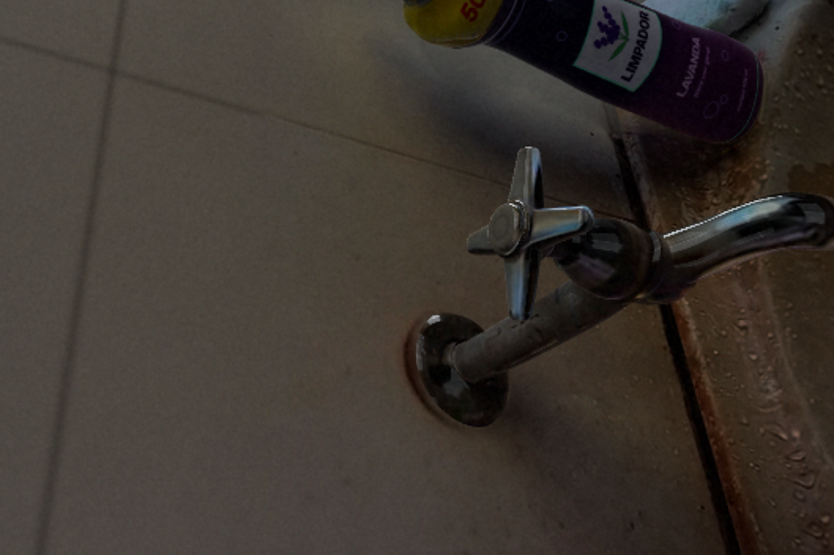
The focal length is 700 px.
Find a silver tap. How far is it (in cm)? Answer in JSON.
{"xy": [457, 368], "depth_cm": 29.7}
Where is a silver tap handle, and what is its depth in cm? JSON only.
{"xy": [524, 251], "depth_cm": 20.1}
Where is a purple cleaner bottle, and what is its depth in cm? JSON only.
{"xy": [604, 41], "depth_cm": 36.1}
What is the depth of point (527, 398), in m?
0.32
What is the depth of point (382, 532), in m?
0.25
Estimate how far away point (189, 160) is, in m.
0.28
